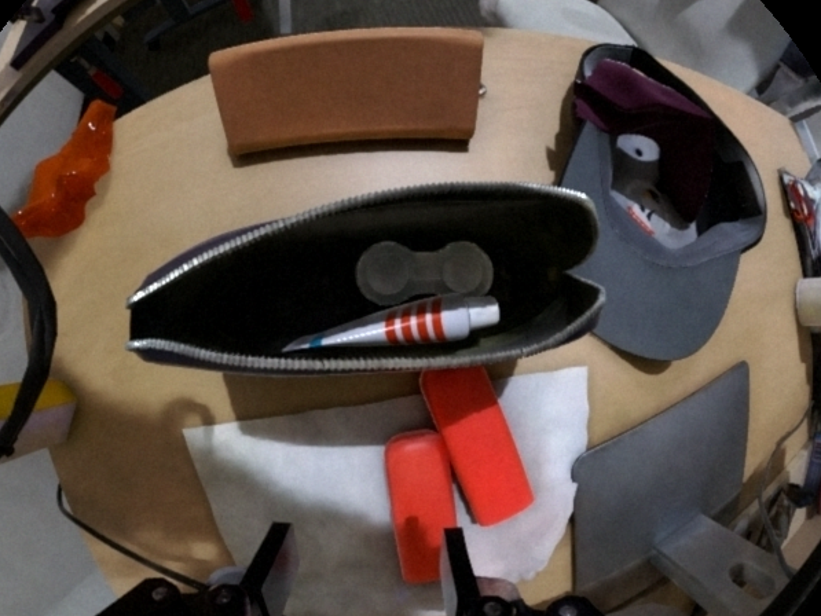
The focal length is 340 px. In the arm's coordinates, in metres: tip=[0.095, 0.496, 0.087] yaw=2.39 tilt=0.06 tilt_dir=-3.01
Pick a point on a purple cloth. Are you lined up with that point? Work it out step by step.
Purple cloth: at (681, 135)
Going straight down, the gripper lands at: (372, 455)
Gap right in the image ≈ 0.217 m
Gap up in the image ≈ 0.219 m
Image right, in the arm's axes = (cos(yaw), sin(yaw)) = (cos(2.39), sin(2.39)) = (-0.731, 0.683)
Image up, in the arm's axes = (-sin(yaw), cos(yaw)) = (-0.683, -0.731)
Move = gap right × image right + gap up × image up = 0.217 × (-0.731, 0.683) + 0.219 × (-0.683, -0.731) = (-0.308, -0.012) m
Goal = tip + move = (0.095, 0.496) + (-0.308, -0.012) = (-0.213, 0.484) m
Distance to move = √((-0.308)² + (-0.012)²) = 0.308 m
Lined up (within 0.02 m)? 0.308 ≥ 0.02, so no
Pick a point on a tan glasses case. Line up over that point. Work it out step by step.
Tan glasses case: at (256, 95)
Going straight down, the gripper lands at: (372, 455)
Gap right in the image ≈ -0.070 m
Gap up in the image ≈ 0.217 m
Image right, in the arm's axes = (cos(yaw), sin(yaw)) = (cos(2.39), sin(2.39)) = (-0.731, 0.683)
Image up, in the arm's axes = (-sin(yaw), cos(yaw)) = (-0.683, -0.731)
Move = gap right × image right + gap up × image up = -0.070 × (-0.731, 0.683) + 0.217 × (-0.683, -0.731) = (-0.097, -0.206) m
Goal = tip + move = (0.095, 0.496) + (-0.097, -0.206) = (-0.002, 0.290) m
Distance to move = √((-0.097)² + (-0.206)²) = 0.228 m
Lined up to begin with (within 0.02 m)? 0.228 ≥ 0.02, so no
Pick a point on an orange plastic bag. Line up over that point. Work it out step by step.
Orange plastic bag: at (63, 201)
Going straight down, the gripper lands at: (372, 455)
Gap right in the image ≈ -0.248 m
Gap up in the image ≈ 0.179 m
Image right, in the arm's axes = (cos(yaw), sin(yaw)) = (cos(2.39), sin(2.39)) = (-0.731, 0.683)
Image up, in the arm's axes = (-sin(yaw), cos(yaw)) = (-0.683, -0.731)
Move = gap right × image right + gap up × image up = -0.248 × (-0.731, 0.683) + 0.179 × (-0.683, -0.731) = (0.059, -0.300) m
Goal = tip + move = (0.095, 0.496) + (0.059, -0.300) = (0.154, 0.196) m
Distance to move = √(0.059² + (-0.300)²) = 0.306 m
Lined up to begin with (within 0.02 m)? 0.306 ≥ 0.02, so no
